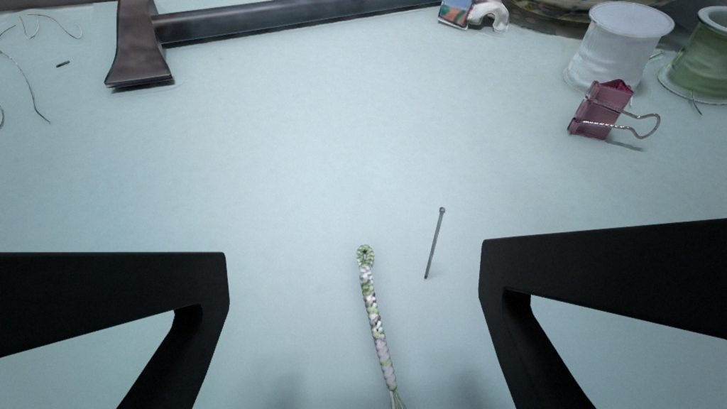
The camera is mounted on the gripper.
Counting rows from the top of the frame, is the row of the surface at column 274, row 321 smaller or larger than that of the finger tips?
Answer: larger
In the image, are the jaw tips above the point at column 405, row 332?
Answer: yes
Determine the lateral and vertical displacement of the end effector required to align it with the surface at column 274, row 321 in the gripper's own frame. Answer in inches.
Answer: left by 1.3 inches, down by 1.8 inches
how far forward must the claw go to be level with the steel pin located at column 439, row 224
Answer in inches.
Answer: 2.1 inches
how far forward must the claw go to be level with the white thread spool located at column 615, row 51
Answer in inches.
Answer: 6.9 inches
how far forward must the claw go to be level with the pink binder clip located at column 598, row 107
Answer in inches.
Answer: 5.7 inches
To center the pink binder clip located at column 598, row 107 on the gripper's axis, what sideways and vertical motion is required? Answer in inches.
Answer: right by 5.4 inches, up by 1.5 inches
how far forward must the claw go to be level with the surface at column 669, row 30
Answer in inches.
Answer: 6.5 inches
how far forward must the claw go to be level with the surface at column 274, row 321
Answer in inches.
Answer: 2.1 inches
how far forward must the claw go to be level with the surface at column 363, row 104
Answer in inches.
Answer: 7.1 inches
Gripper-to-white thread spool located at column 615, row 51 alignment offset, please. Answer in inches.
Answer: right by 6.3 inches, up by 2.8 inches
